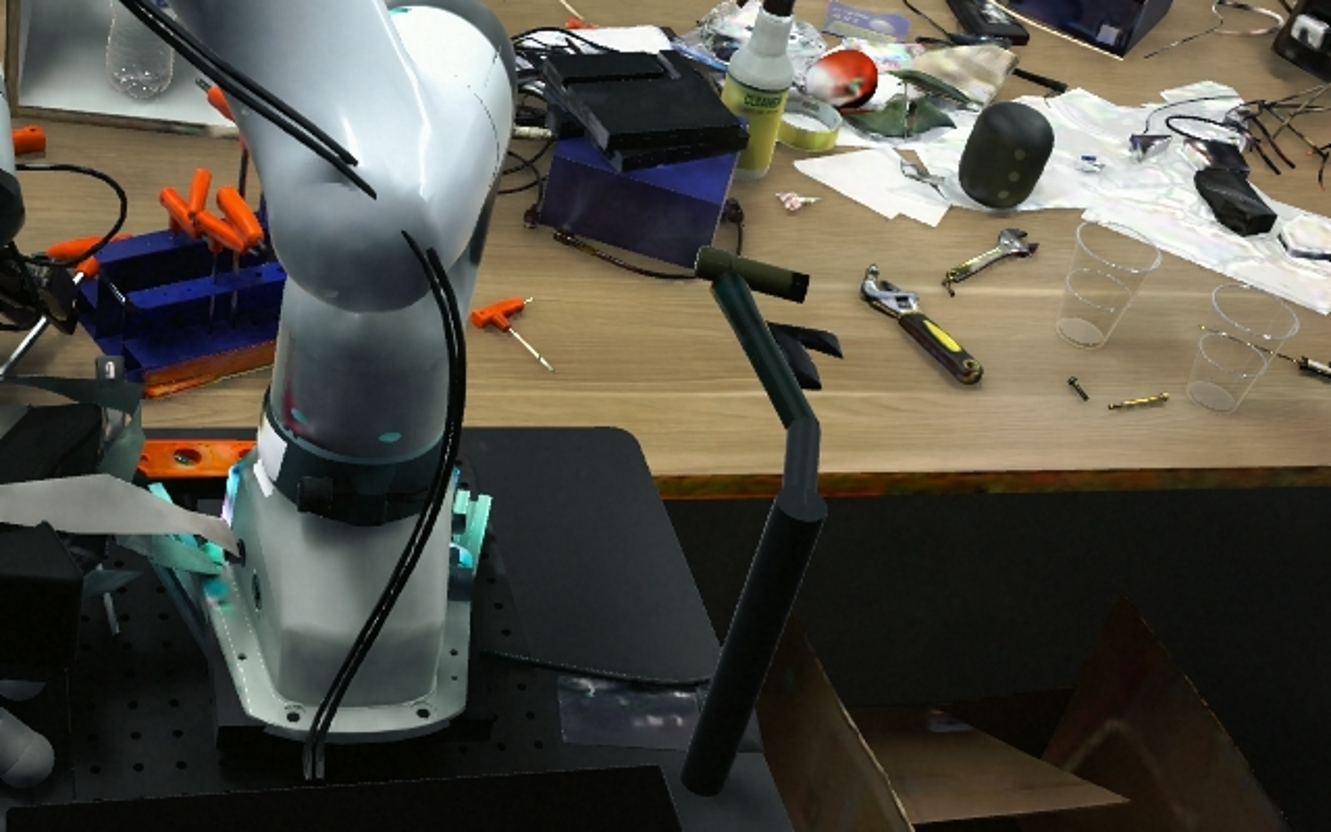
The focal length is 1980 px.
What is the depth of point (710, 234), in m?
1.94
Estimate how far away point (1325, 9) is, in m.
2.66
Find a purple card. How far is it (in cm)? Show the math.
Pixel: (847, 19)
Edges: (826, 16), (906, 34)
Size in pixels = √((906 - 826)² + (34 - 16)²) = 82 px
True size ≈ 10.4 cm
Depth = focal length · true size / size in pixels = 1980 · 10.4 / 82 = 251.1 cm
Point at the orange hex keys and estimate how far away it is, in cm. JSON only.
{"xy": [231, 204], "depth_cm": 160.4}
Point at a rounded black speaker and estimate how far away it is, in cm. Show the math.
Pixel: (1020, 138)
Edges: (1003, 101), (1009, 207)
Size in pixels = √((1009 - 1003)² + (207 - 101)²) = 106 px
True size ≈ 11.6 cm
Depth = focal length · true size / size in pixels = 1980 · 11.6 / 106 = 216.7 cm
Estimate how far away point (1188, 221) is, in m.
2.29
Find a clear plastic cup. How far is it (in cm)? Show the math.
Pixel: (1103, 302)
Edges: (1057, 332), (1131, 229)
Size in pixels = √((1131 - 1057)² + (332 - 229)²) = 127 px
True size ≈ 12.8 cm
Depth = focal length · true size / size in pixels = 1980 · 12.8 / 127 = 199.6 cm
